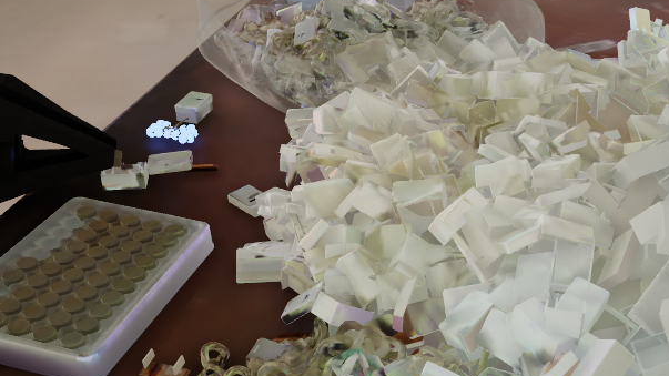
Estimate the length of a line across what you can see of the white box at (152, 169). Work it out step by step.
Real size ≈ 6.1 cm
Endpoints: (102, 184), (193, 158)
Size in the image = √((193 − 102)² + (184 − 158)²) = 95 px
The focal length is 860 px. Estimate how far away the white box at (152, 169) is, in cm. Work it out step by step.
Distance from the camera = focal length × real size ÷ size in the image = 860 × 6.1 ÷ 95 = 55.2 cm
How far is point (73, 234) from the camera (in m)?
0.510
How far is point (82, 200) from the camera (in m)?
0.531
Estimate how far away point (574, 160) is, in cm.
44.5
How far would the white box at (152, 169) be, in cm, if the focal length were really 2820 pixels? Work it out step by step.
Distance from the camera = focal length × real size ÷ size in the image = 2820 × 6.1 ÷ 95 = 181.1 cm
